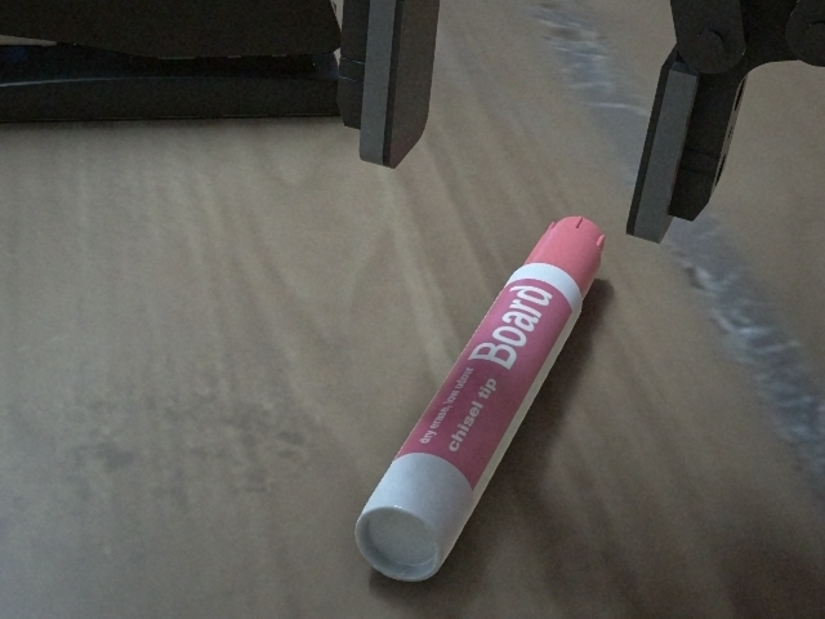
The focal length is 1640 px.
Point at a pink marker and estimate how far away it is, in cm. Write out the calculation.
Location: (450, 454)
Opposite edges: (433, 398), (508, 443)
Apparent size = √((508 − 433)² + (443 − 398)²) = 87 px
Real size ≈ 1.8 cm
Depth = focal length × real size / apparent size = 1640 × 1.8 / 87 = 33.9 cm
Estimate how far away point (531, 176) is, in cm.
44.6
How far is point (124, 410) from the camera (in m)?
0.347
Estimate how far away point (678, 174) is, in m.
0.306
